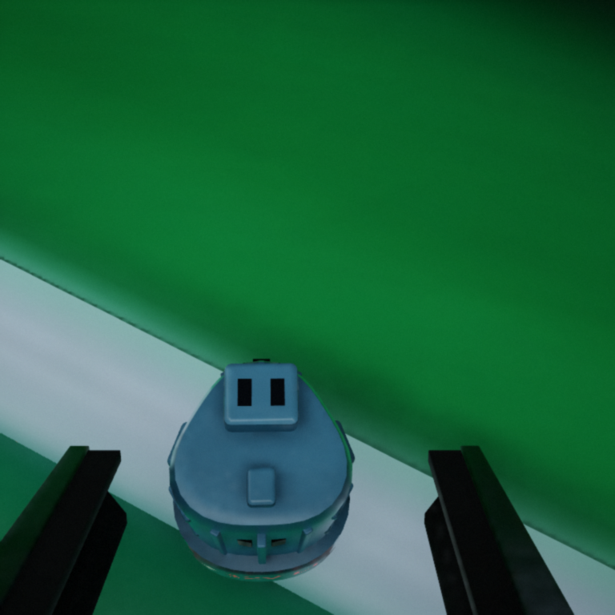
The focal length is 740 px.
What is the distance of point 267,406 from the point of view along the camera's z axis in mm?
146

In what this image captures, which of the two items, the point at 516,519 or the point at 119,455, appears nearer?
the point at 516,519

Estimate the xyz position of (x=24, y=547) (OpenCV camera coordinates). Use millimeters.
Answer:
(-53, 45, 138)

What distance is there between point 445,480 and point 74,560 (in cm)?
7.7

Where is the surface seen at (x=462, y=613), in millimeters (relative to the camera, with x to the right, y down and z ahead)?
(30, 59, 143)

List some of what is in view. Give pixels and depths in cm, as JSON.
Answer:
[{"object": "blue cylinder", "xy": [269, 506], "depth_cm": 14.3}]

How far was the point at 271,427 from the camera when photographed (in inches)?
5.77

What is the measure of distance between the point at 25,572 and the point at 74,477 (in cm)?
3.1

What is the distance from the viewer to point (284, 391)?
0.147m

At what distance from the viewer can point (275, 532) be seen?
146mm

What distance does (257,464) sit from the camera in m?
0.147

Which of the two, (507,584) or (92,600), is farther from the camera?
(92,600)

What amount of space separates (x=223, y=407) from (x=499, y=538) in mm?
59

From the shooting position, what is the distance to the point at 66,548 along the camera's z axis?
0.139 metres

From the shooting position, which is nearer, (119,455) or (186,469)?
(186,469)

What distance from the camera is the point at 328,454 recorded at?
0.149 metres

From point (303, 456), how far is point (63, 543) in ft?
0.158

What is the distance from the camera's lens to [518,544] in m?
0.139
